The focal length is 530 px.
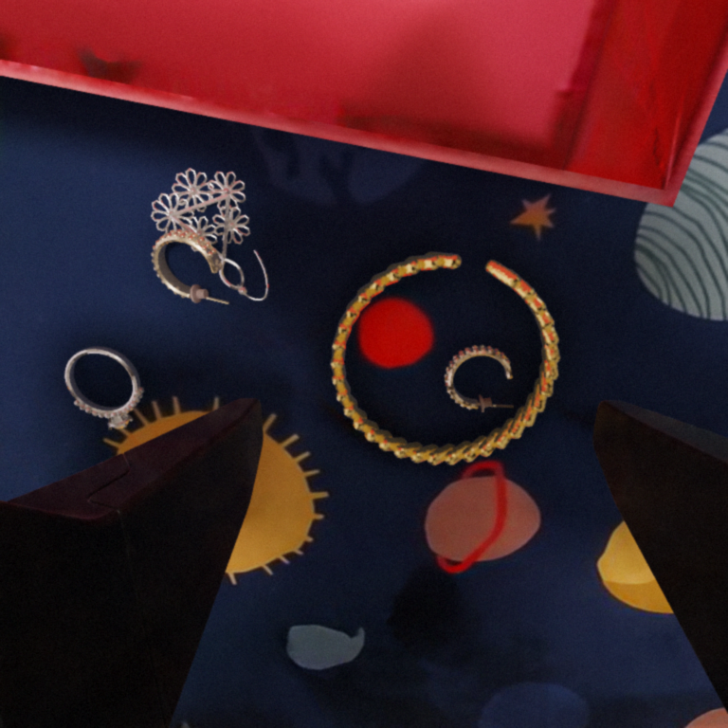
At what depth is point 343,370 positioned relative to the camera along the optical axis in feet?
0.456

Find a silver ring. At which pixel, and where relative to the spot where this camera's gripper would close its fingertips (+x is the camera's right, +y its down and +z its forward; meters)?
[120,421], offset (-0.081, 0.003, 0.038)

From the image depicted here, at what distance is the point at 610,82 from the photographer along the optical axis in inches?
4.02

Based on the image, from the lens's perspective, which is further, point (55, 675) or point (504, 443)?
point (504, 443)

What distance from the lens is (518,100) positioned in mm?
116

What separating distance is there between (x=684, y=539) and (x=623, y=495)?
16 mm

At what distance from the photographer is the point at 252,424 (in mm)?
103

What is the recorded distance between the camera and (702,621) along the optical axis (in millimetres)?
79

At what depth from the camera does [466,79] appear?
4.51 inches

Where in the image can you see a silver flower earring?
(172,214)

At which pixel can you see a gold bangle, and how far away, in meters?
(529, 413), 0.141 meters

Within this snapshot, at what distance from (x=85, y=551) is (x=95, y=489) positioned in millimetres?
12

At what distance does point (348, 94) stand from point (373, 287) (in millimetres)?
43

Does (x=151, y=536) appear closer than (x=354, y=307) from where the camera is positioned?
Yes

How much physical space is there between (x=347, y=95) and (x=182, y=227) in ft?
0.165

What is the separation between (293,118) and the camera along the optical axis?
7.4cm

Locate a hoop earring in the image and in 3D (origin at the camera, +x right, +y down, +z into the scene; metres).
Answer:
(206, 250), at (-0.037, -0.027, 0.125)

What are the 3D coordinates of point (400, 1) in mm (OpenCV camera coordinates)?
(8, -75, 110)

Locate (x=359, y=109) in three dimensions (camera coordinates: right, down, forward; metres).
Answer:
(-0.001, -0.056, 0.118)

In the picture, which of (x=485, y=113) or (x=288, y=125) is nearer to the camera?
(x=288, y=125)

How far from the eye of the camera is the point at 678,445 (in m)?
0.082
